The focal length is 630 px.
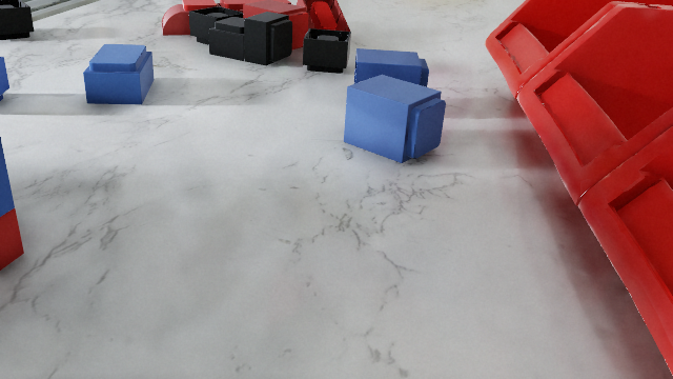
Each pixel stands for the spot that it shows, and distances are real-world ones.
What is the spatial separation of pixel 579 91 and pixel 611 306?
0.379 ft

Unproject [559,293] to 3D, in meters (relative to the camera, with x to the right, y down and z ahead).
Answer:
(0.081, 0.038, 0.228)

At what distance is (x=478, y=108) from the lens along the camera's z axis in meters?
0.400

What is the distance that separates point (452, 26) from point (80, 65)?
13.62 inches

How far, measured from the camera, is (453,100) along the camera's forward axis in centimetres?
41.2

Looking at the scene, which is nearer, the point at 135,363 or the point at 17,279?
the point at 135,363

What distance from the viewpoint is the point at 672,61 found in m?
0.316

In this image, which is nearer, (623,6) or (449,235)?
(449,235)

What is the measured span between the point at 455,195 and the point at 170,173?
0.134 meters

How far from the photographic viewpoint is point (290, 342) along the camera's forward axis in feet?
0.643

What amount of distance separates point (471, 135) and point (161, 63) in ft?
0.748

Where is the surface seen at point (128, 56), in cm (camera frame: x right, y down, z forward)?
(-12.5, -8.0, 37.6)

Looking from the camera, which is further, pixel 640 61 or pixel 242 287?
pixel 640 61

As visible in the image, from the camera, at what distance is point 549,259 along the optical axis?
0.247 meters

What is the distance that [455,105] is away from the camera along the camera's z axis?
40.3 cm

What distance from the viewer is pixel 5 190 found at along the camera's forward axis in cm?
21.5

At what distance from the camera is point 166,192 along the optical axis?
27.8 centimetres
